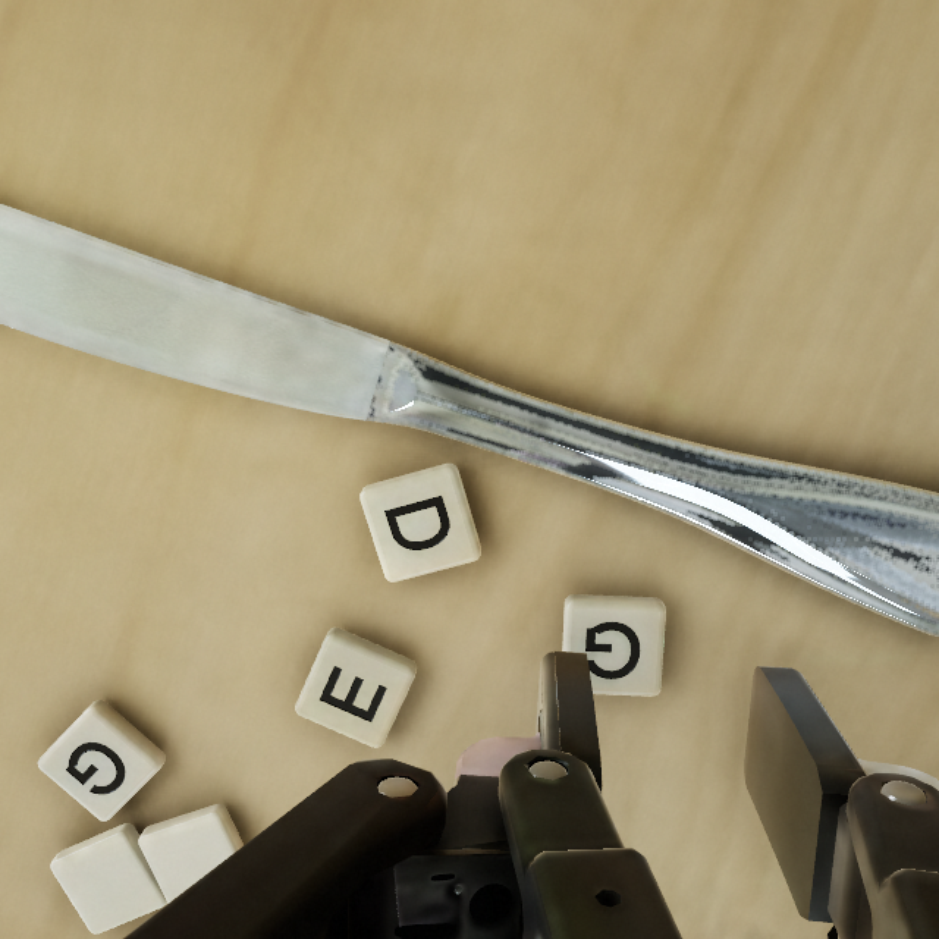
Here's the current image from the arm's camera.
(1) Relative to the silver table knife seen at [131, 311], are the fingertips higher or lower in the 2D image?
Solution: Lower
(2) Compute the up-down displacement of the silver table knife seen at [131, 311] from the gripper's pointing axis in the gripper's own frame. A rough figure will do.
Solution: Up: 7 centimeters
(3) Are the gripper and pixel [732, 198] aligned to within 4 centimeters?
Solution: No
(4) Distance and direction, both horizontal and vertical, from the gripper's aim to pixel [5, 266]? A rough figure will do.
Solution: Left: 12 centimeters and up: 7 centimeters
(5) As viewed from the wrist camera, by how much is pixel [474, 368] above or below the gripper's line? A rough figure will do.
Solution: Up: 5 centimeters
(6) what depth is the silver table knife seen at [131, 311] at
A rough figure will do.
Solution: 18 centimeters
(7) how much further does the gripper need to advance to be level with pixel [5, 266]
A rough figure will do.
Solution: 2 centimeters
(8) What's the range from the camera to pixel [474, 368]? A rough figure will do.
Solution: 18 centimeters
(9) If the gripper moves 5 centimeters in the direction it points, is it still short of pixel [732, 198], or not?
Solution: No
